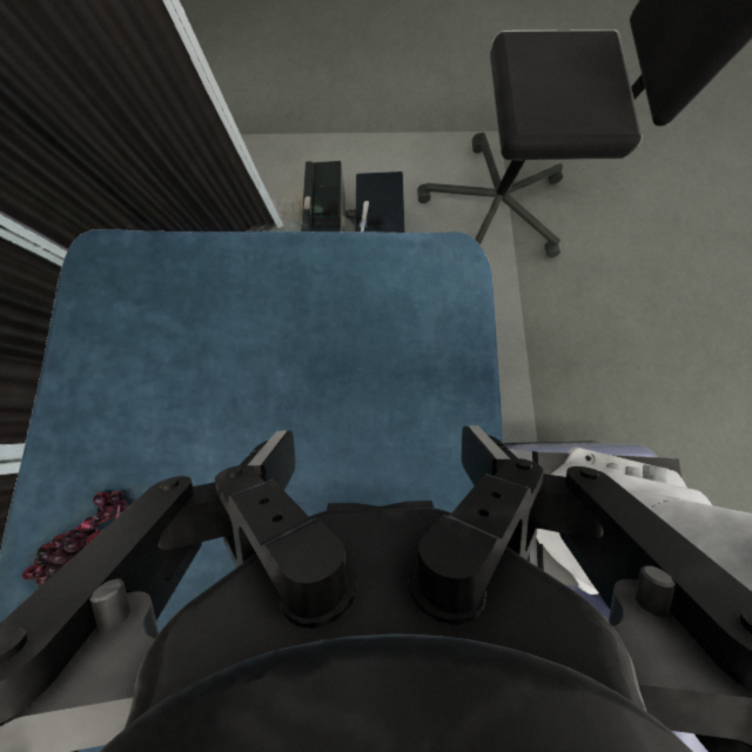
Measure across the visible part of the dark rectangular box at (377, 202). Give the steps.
Actual size: about 19.2 cm
Endpoints: (356, 202), (403, 202)
Size in pixels = 403 - 356 = 47 px
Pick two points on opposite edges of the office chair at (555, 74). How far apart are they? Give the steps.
Actual size: about 53.8 cm
Endpoints: (506, 30), (636, 147)
Size in pixels = sqrt((636 - 506)^2 + (147 - 30)^2) = 175 px
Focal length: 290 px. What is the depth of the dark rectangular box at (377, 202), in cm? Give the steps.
Depth = focal length * actual size / size in pixels = 290 * 19.2 / 47 = 118.5 cm
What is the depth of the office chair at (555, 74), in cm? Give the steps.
Depth = focal length * actual size / size in pixels = 290 * 53.8 / 175 = 89.2 cm
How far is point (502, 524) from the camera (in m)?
0.065
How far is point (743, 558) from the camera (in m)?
0.190
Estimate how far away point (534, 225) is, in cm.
122.4
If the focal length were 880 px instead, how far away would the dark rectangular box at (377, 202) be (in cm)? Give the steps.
Depth = focal length * actual size / size in pixels = 880 * 19.2 / 47 = 359.5 cm
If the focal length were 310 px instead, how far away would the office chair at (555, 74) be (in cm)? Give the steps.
Depth = focal length * actual size / size in pixels = 310 * 53.8 / 175 = 95.3 cm
